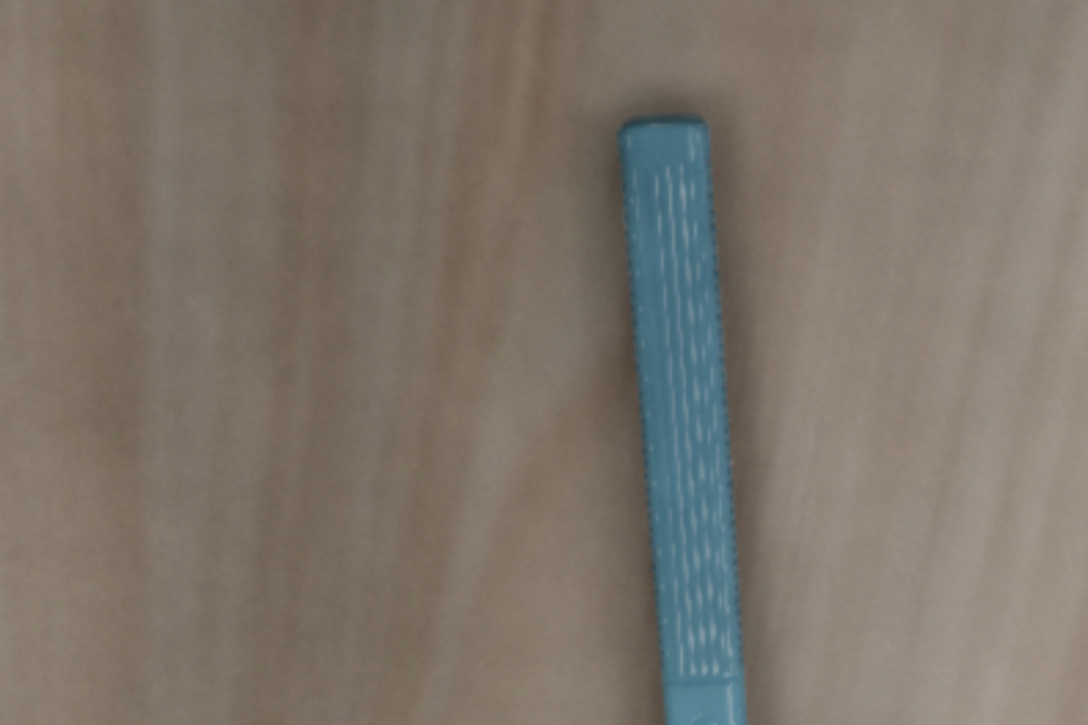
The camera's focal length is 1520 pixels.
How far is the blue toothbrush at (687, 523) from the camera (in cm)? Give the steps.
True size: about 1.2 cm
Edge pixels: (647, 526), (735, 520)
Size in the image = sqrt((735 - 647)^2 + (526 - 520)^2) = 88 px
Depth = focal length * true size / size in the image = 1520 * 1.2 / 88 = 20.7 cm
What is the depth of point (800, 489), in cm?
21.6
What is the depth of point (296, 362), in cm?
20.7
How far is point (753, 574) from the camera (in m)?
0.222
